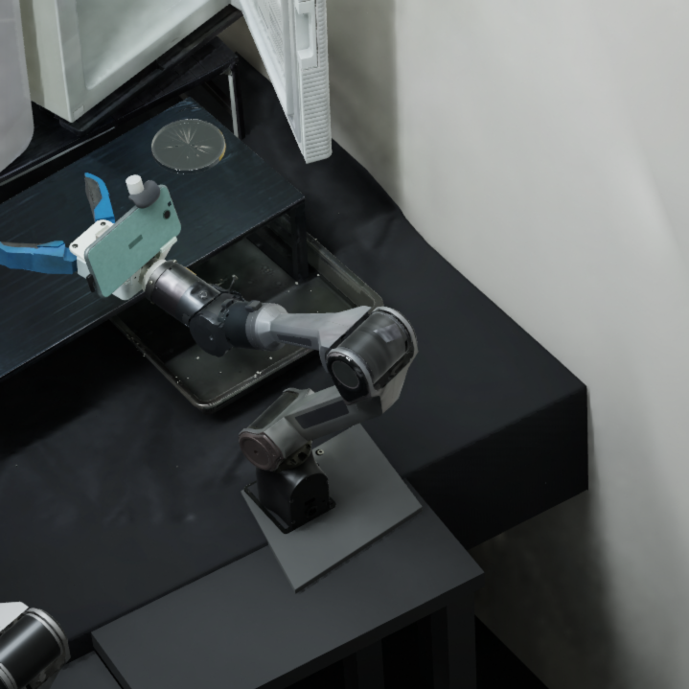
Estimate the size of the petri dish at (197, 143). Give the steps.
Actual size ≈ 9.8 cm
Edge pixels: (151, 146), (225, 146)
Size in the image = 225 − 151 = 74 px
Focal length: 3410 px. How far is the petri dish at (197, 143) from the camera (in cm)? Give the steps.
Distance from the camera = focal length × actual size / size in the image = 3410 × 9.8 / 74 = 451.6 cm
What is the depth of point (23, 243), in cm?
416.8
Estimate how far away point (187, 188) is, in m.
4.44
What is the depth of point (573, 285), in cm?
429.7
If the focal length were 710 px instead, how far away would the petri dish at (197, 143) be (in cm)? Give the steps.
Distance from the camera = focal length × actual size / size in the image = 710 × 9.8 / 74 = 94.0 cm
